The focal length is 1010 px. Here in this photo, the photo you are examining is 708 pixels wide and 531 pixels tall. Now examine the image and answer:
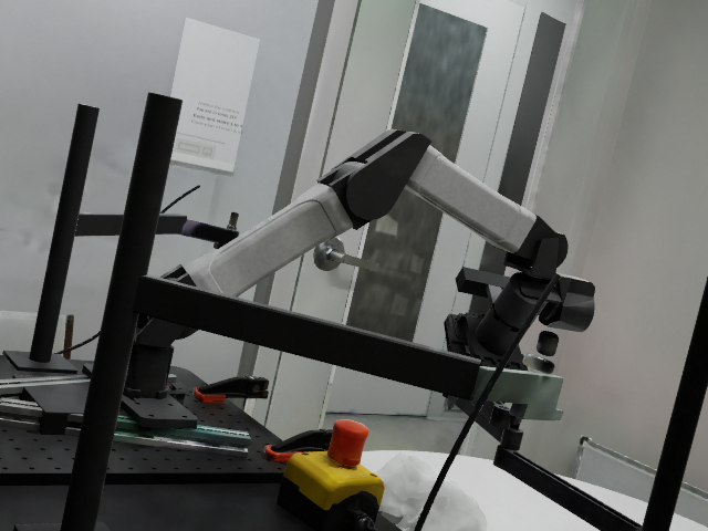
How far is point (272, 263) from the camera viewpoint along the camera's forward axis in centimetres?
117.5

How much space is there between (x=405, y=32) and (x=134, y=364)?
5.013ft

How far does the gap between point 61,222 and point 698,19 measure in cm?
210.6

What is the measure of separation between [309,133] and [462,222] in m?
1.164

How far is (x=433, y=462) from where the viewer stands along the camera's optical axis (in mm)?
1837

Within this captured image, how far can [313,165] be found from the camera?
94.11 inches

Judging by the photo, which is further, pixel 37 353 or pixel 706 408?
pixel 706 408

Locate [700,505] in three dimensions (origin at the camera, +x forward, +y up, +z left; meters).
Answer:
(2.607, -0.621, -0.899)

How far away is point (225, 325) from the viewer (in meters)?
0.800

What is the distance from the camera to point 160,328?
3.710ft

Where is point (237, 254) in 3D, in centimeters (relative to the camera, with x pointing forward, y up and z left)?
(116.0, 1.2, 13.5)

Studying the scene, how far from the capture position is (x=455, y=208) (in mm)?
1233

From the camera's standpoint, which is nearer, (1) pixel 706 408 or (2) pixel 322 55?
(2) pixel 322 55

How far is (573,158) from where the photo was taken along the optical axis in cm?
289.4

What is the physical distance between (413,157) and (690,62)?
190.6cm

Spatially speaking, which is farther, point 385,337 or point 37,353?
point 37,353

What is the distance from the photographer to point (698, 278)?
8.915ft
